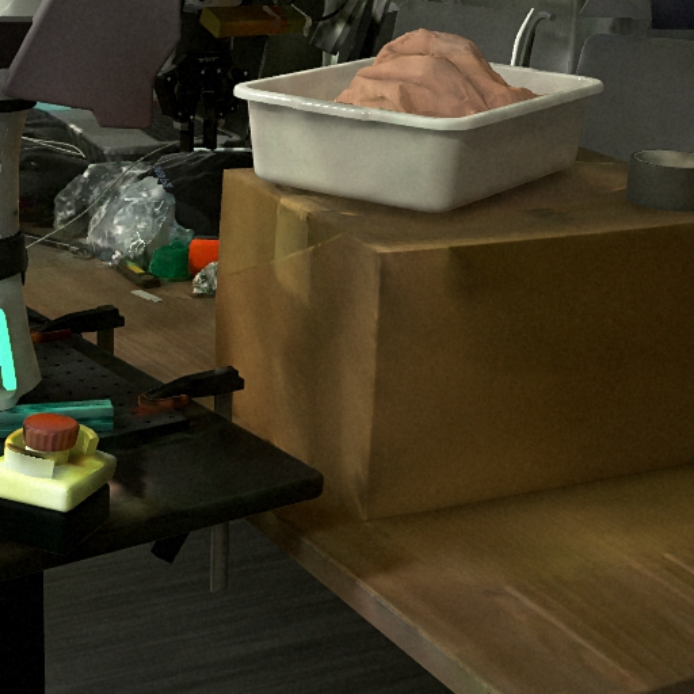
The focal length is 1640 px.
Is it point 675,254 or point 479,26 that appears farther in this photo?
point 479,26

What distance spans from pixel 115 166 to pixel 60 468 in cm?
131.6

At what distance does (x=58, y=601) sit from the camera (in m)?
2.843

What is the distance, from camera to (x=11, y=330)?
1.444m

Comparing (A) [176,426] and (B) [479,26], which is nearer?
(A) [176,426]

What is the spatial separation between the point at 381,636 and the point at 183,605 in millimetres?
351

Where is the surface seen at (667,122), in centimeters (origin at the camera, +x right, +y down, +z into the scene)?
(57.9, -40.5, 297.2)

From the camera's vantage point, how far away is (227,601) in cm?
287.2

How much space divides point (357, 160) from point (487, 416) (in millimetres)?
277

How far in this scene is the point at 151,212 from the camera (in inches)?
90.44

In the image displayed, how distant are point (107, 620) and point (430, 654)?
1.550 metres

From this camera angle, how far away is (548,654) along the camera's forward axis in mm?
1309

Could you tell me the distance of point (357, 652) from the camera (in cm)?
272.0

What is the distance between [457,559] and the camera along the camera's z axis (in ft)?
4.808

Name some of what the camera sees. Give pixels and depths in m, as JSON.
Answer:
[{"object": "clear plastic bag", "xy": [110, 233], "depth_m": 2.311}, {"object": "white plastic box", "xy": [426, 159], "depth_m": 1.545}, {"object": "grey tape roll", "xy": [666, 183], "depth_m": 1.633}, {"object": "stop button", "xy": [68, 469], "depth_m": 1.251}]

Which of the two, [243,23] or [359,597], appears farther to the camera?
[243,23]

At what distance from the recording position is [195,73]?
1996 millimetres

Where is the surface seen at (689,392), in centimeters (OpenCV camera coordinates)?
(34.7, 4.6, 166.6)
